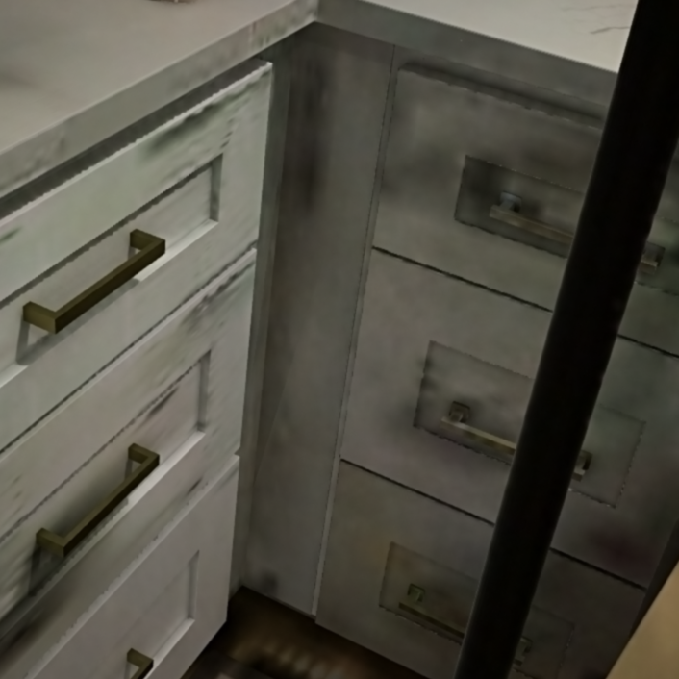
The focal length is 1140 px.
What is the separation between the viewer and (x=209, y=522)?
1.240m

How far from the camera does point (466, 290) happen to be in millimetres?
1081

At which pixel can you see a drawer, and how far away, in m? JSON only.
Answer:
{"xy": [83, 296], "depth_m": 0.816}

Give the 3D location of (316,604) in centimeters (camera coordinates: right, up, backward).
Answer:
(-2.8, -33.4, -143.9)

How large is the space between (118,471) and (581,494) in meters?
0.454

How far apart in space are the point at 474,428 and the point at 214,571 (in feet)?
1.233

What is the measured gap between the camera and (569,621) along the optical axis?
1231 mm

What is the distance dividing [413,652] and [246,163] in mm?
659

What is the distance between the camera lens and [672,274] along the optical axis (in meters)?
0.980

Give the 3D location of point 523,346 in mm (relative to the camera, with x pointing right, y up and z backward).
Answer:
(175, -7, -1082)

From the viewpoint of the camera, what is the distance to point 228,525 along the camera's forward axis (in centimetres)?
129.8

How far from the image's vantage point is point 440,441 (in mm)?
1186

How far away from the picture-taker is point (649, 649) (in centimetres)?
67.1

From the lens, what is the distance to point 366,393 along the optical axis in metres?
1.201

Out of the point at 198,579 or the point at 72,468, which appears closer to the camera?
the point at 72,468

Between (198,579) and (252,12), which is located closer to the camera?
(252,12)

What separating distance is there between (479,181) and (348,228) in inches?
6.44

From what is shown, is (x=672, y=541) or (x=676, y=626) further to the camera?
(x=672, y=541)
